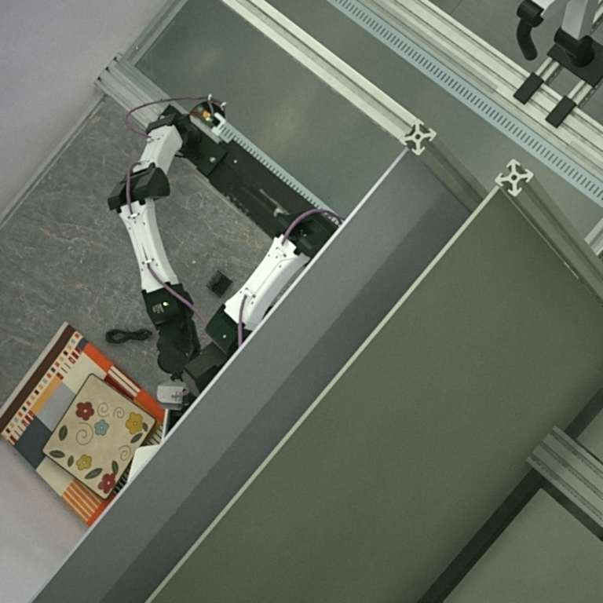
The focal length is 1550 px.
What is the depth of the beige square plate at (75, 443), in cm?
335.8
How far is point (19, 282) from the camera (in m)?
3.582
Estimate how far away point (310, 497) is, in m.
2.392
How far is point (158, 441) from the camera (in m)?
3.332
